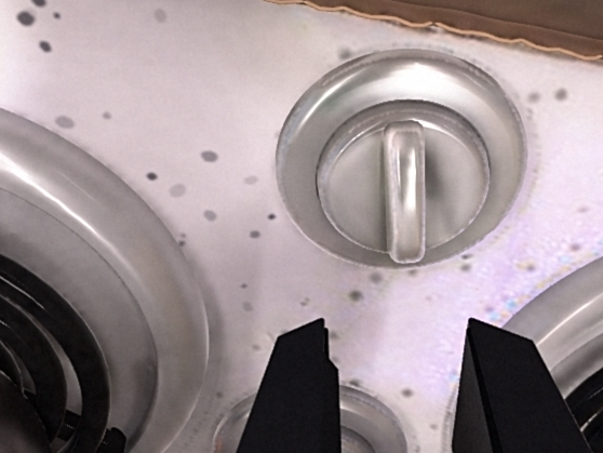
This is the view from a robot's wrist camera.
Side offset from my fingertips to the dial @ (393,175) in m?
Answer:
0.002 m to the right
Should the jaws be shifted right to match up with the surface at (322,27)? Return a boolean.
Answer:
false
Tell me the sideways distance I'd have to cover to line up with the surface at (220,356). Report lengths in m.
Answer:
0.035 m to the left
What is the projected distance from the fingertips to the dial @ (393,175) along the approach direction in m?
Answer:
about 0.038 m
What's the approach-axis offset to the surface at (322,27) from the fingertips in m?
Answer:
about 0.056 m
